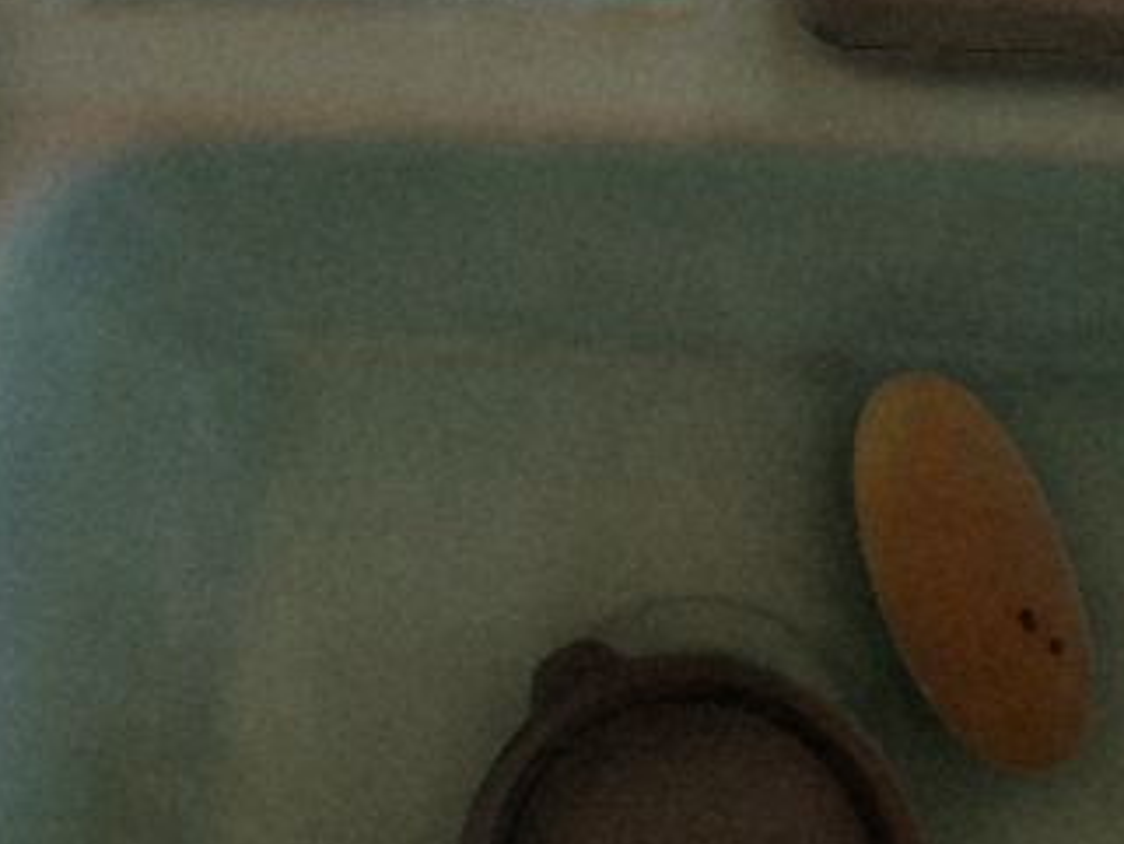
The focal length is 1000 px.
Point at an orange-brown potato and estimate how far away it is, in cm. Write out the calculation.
Pixel: (1020, 642)
Edges: (893, 378), (1049, 770)
Span in the image = √((1049 - 893)² + (770 - 378)²) = 422 px
Physical span ≈ 6.5 cm
Distance from the camera = focal length × physical span / span in the image = 1000 × 6.5 / 422 = 15.4 cm
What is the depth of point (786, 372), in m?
0.190
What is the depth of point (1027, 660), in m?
0.147
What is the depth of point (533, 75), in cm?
14.2
